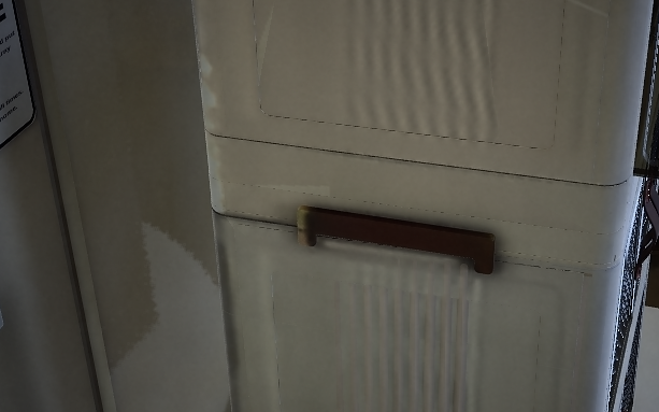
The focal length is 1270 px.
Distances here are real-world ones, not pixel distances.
> How far do you reckon the spot at pixel <158, 131> is from the spot at pixel <45, 364>? Tell me briefly.
Looks like 10.1in.
> How far do you reckon the spot at pixel <528, 351> is from the spot at pixel <653, 281>? Tell me briefly.
Looks like 82.8in.
> How far do you reckon the spot at pixel <656, 359> is from the spot at pixel <36, 47>? Tell me briefly.
Looks like 35.0in.
